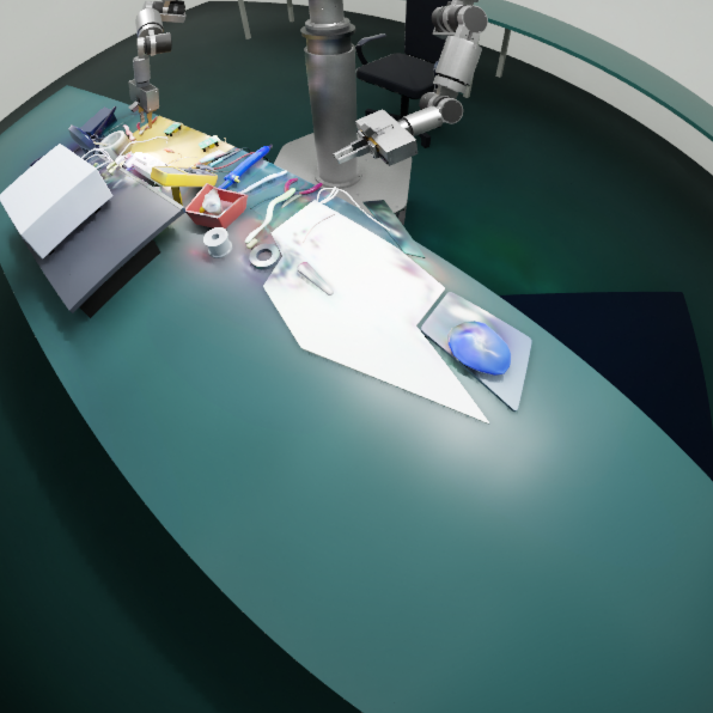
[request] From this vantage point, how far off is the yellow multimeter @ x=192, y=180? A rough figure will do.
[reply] 92 centimeters.
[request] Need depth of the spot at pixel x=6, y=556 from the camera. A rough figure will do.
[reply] 111 centimeters.
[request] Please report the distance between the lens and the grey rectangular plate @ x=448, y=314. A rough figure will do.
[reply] 81 centimeters.
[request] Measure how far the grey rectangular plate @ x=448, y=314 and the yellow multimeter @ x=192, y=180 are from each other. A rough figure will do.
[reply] 73 centimeters.
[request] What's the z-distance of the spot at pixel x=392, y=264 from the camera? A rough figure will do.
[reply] 86 centimeters.
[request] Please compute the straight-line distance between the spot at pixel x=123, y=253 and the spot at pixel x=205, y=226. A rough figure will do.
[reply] 23 centimeters.
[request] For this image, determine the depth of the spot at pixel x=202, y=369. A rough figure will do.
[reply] 76 centimeters.
